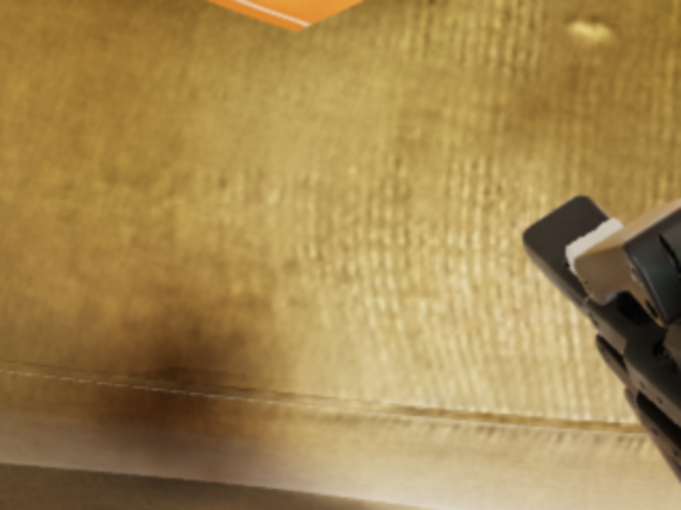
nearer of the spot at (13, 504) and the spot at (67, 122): the spot at (67, 122)
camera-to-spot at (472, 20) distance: 795 mm
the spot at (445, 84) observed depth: 789 mm
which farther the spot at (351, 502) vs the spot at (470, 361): the spot at (351, 502)
